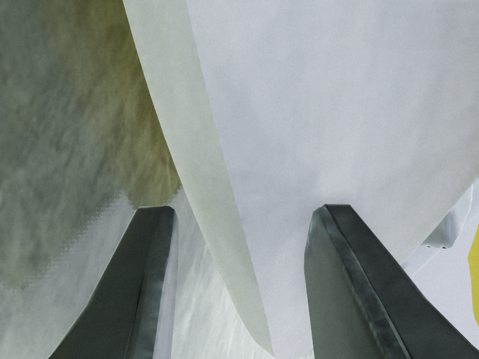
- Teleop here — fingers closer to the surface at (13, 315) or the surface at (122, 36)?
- the surface at (13, 315)
